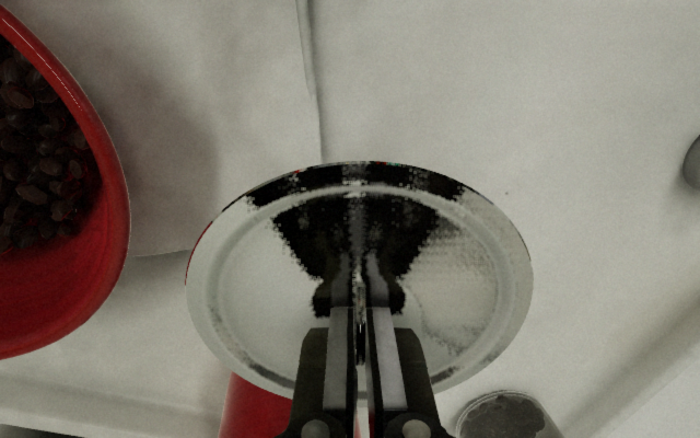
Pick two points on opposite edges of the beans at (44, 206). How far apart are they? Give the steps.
Physical span ≈ 3.5 cm
Endpoints: (3, 218), (80, 196)
Span in the image = √((80 - 3)² + (218 - 196)²) = 80 px
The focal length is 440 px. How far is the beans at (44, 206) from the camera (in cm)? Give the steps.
Depth = focal length · physical span / span in the image = 440 · 3.5 / 80 = 19.2 cm
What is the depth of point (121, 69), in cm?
18.8
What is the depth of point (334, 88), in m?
0.205
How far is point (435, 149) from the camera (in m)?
0.225
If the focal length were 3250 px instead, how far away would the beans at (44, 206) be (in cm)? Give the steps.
Depth = focal length · physical span / span in the image = 3250 · 3.5 / 80 = 142.2 cm
